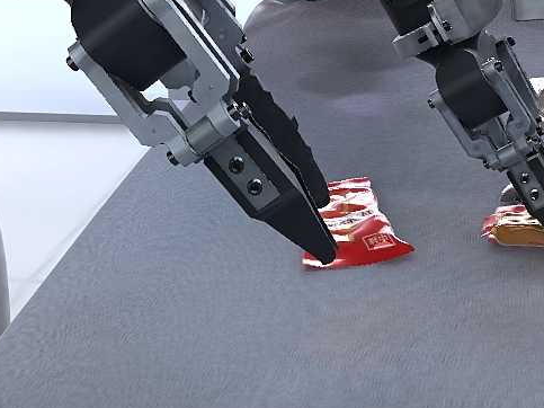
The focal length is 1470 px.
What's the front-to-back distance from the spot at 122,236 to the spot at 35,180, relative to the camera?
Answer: Approximately 111.0 centimetres
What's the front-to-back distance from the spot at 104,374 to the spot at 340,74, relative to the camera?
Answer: Approximately 46.4 centimetres
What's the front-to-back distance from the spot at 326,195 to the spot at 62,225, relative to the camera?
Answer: Approximately 128.1 centimetres
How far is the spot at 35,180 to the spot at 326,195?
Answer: Approximately 148.6 centimetres
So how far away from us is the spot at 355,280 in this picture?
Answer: Approximately 82.6 centimetres
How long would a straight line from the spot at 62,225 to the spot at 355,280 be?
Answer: Approximately 107.2 centimetres
